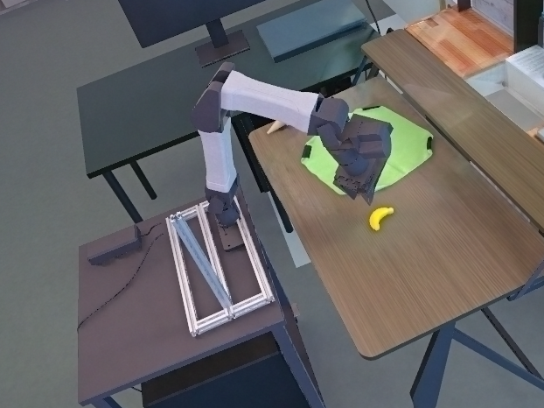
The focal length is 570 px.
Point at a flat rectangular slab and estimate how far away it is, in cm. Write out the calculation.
Location: (326, 21)
Endpoints: (265, 45), (357, 8)
Size in pixels = √((357 - 265)² + (45 - 8)²) = 99 px
Physical size ≈ 36.3 cm
Distance = focal length × physical size / size in pixels = 570 × 36.3 / 99 = 209.0 cm
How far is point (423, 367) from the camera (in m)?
1.18
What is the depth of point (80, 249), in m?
1.55
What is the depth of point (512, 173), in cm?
111.3
